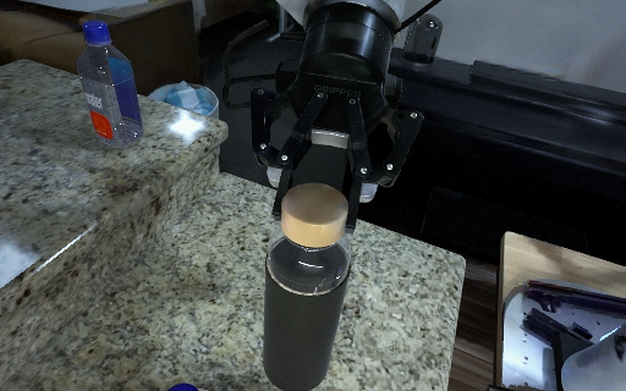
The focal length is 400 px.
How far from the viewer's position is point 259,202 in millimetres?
741

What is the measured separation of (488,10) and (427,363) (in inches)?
61.04

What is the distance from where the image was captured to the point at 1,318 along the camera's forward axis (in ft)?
1.36

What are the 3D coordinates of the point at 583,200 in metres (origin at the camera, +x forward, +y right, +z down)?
(1.804, 1.228, 0.025)

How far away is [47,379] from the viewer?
46.4cm

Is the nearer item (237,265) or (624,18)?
(237,265)

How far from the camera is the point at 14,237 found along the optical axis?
472 mm

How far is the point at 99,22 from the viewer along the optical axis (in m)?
0.54

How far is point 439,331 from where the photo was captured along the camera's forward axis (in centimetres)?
56.8

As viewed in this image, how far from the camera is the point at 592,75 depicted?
1.60 meters

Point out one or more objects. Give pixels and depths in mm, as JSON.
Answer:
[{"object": "clear water bottle", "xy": [114, 88], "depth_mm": 565}, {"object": "dark bottle", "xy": [313, 315], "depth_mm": 323}]

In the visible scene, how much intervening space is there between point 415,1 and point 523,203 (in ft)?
3.48

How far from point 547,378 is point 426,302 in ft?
0.66

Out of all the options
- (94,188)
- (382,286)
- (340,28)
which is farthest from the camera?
(382,286)

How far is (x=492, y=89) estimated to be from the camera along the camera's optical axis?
152.8 centimetres

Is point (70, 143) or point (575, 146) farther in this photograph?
point (575, 146)

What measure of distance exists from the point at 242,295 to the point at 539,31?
1.62 metres

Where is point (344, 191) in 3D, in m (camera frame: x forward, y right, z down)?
(1.918, 0.150, -0.021)
